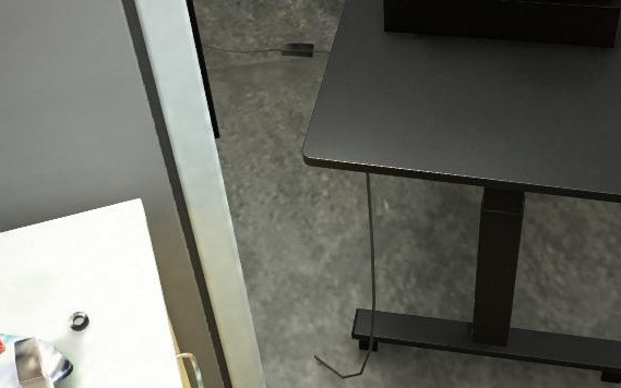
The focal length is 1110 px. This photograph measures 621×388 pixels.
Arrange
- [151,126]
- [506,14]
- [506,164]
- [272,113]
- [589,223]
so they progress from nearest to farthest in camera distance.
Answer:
[151,126] → [506,164] → [506,14] → [589,223] → [272,113]

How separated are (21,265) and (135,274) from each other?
0.172 meters

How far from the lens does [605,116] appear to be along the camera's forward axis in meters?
1.826

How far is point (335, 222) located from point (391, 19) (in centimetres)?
86.8

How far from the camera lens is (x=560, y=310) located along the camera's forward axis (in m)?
2.540

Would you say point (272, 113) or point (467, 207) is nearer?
point (467, 207)

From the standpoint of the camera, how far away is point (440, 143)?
5.954ft

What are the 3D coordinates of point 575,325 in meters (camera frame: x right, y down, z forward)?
(0.599, 0.297, 2.512)

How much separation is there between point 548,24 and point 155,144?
729mm

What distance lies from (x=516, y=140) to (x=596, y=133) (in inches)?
5.09

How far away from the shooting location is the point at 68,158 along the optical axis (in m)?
1.596

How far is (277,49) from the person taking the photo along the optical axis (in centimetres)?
311.6

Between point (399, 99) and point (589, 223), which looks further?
point (589, 223)

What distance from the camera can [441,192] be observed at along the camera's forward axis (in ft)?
9.103

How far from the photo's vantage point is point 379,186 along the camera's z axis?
2799 millimetres

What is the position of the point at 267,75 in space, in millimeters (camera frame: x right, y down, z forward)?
(-117, -326, 3069)

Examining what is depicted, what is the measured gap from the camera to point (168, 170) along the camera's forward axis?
1.675m
